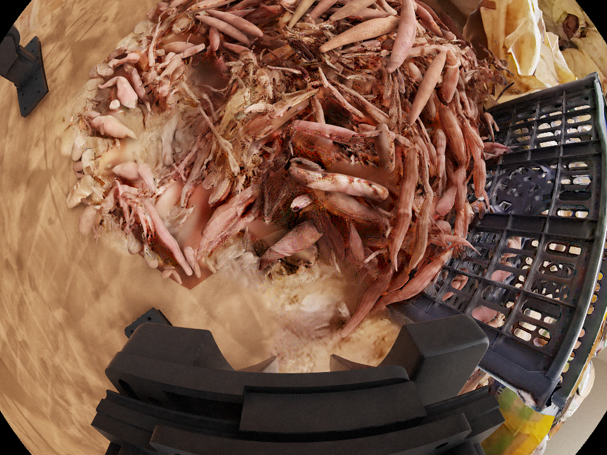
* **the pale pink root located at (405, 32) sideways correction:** Right: 11.7 centimeters.
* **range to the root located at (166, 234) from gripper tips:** 22.8 centimeters.
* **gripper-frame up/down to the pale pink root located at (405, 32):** Up: 27.0 centimeters.
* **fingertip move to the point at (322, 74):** Right: 2.4 centimeters, up: 20.8 centimeters, forward: 16.5 centimeters.
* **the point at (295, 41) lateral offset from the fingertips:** Left: 0.5 centimeters.
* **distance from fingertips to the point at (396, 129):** 27.1 centimeters.
